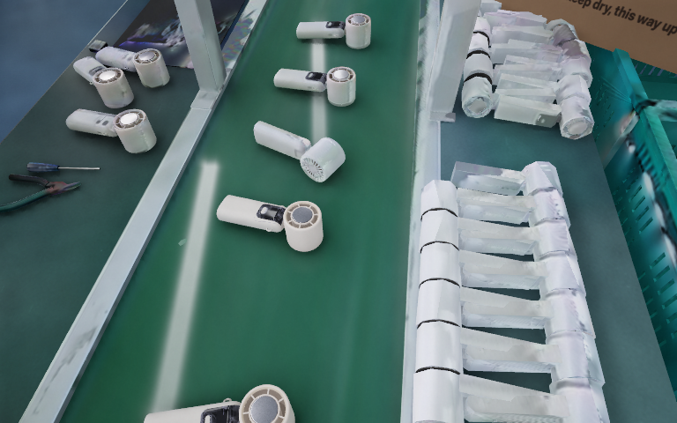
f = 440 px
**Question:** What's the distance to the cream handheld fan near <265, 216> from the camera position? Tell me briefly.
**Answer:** The camera sees the cream handheld fan near <265, 216> at a depth of 65.3 cm.

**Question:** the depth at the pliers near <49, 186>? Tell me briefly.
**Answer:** The estimated depth of the pliers near <49, 186> from the camera is 71.5 cm.

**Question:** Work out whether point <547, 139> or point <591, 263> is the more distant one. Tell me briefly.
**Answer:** Of point <547, 139> and point <591, 263>, the one with the larger depth is point <547, 139>.

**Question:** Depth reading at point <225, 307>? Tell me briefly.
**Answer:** The camera sees point <225, 307> at a depth of 60.7 cm.

